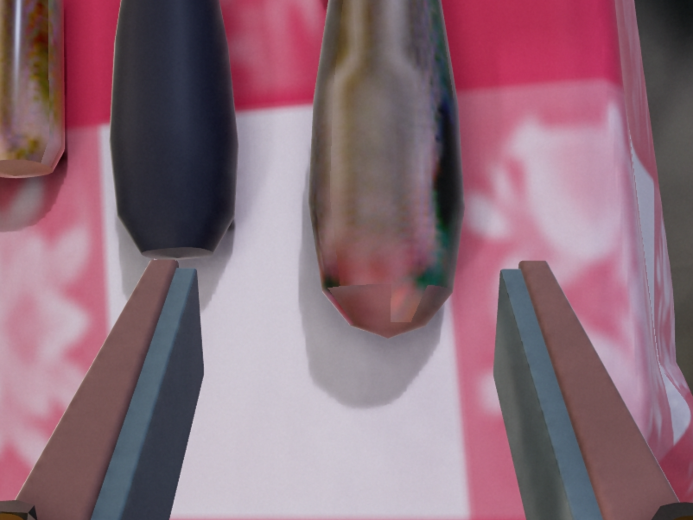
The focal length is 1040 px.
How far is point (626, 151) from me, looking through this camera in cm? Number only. 24.6
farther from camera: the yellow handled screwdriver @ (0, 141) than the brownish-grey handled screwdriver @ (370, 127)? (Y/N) Y
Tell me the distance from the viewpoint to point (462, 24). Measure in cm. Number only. 24.9
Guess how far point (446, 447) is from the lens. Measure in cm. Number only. 24.1
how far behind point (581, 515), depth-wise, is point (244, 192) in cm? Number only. 15.3
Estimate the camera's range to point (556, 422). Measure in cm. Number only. 12.1
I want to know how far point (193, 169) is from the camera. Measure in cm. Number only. 23.4
